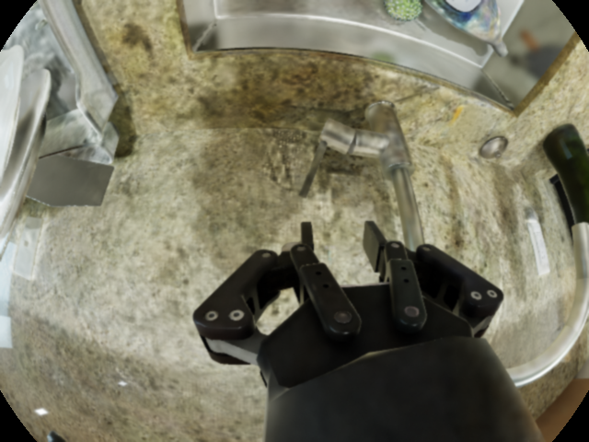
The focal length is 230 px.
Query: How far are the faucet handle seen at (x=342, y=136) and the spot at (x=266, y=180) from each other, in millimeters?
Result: approx 112 mm
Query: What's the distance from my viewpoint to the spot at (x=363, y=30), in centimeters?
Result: Maybe 27.5 cm.
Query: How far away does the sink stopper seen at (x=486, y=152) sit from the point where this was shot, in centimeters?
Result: I'd say 33.2 cm.
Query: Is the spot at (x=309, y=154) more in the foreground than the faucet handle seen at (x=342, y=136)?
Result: No
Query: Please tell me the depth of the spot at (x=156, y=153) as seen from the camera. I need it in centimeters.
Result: The depth is 30.1 cm.
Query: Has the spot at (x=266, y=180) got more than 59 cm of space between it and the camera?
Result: No
